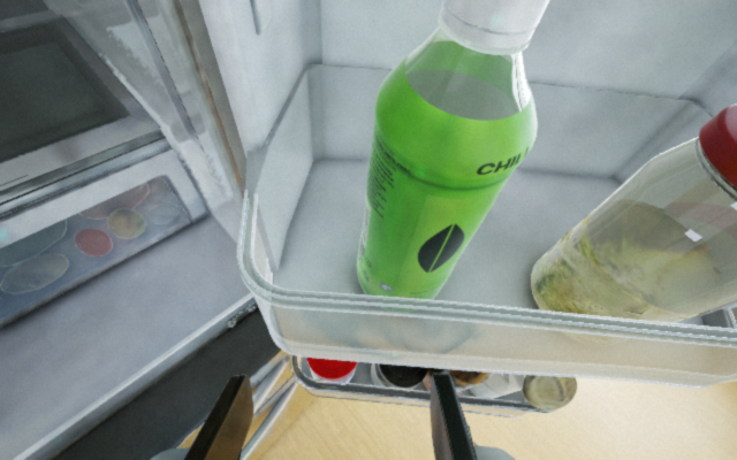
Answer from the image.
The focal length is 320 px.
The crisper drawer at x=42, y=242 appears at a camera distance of 44.8 centimetres.
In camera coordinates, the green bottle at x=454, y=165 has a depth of 10.9 centimetres.
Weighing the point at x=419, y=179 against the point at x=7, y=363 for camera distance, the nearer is the point at x=419, y=179.
